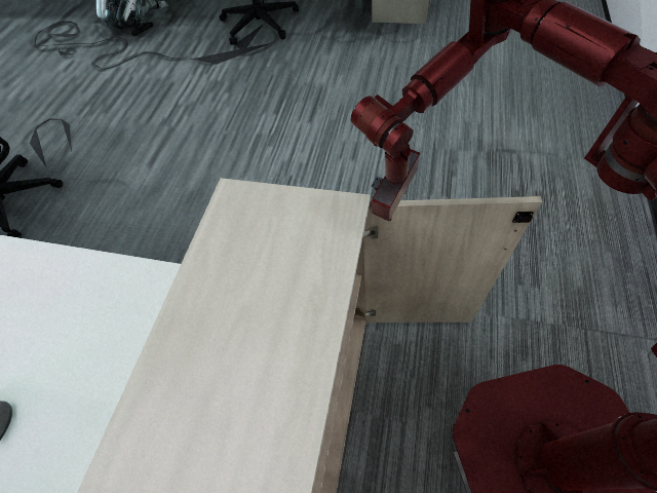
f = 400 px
How far off is point 54,327 from whoever took this picture in inches?
=> About 41.9 inches.
For this photo, is point 195,312 or point 90,273 closer to the camera?
=> Point 195,312.
checking depth order, point 399,157 or the cabinet door at pixel 428,259 nearer the camera?
=> Point 399,157.
Not the pixel distance, the real one: how far is the cabinet door at pixel 428,259 from point 459,292 in inches?
=> About 10.9 inches.
I want to know how far point 200,253 is from the camera. Report lengths in inches.
=> About 38.0 inches.
what is distance of point 383,230 to the camera
Report lengths in inches.
=> About 43.7 inches.
Not the pixel distance, the real one: how far is point 54,327 from point 200,253 in inches?
=> About 18.7 inches.
Need depth of point 459,292 from the camera. Report lengths in inches.
=> About 56.1 inches.
